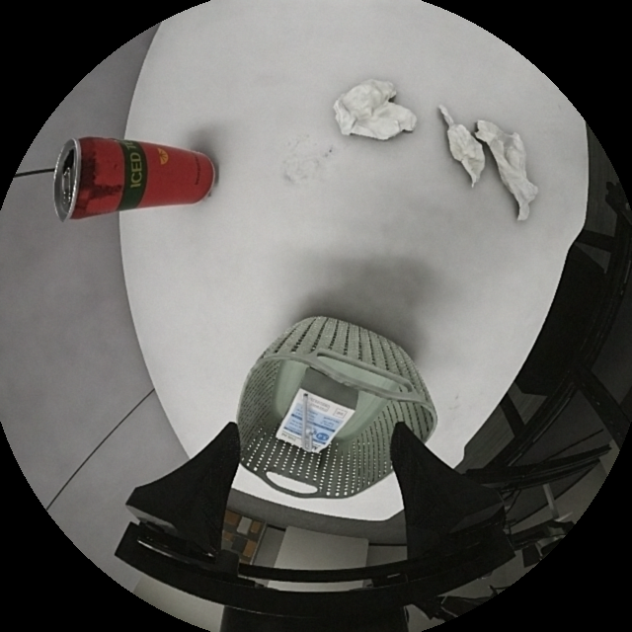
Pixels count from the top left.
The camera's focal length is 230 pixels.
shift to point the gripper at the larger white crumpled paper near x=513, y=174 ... 16.8 centimetres to the right, 18.0 centimetres up.
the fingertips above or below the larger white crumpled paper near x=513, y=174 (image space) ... Below.
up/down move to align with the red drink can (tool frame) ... 15.9 centimetres up.
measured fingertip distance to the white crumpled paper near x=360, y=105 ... 23.4 centimetres.
